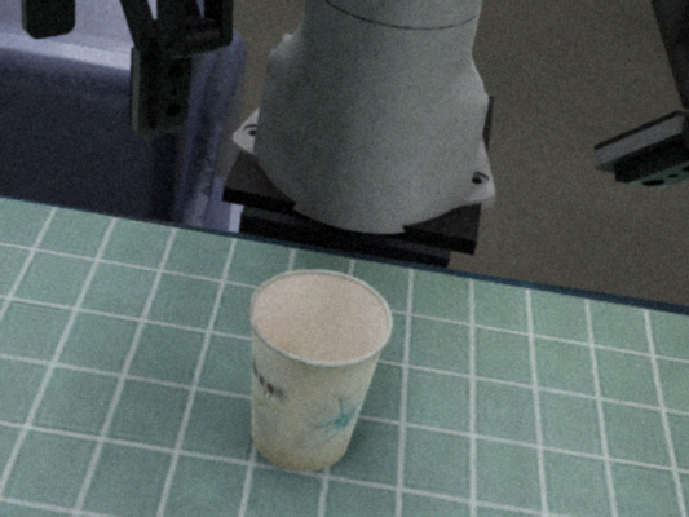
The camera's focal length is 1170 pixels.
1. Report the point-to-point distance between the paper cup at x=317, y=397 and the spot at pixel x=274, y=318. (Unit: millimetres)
58
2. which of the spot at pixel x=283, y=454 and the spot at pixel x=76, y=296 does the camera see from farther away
spot at pixel x=76, y=296
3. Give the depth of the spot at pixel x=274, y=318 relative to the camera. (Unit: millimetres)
593
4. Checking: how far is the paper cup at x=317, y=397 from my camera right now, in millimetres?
553
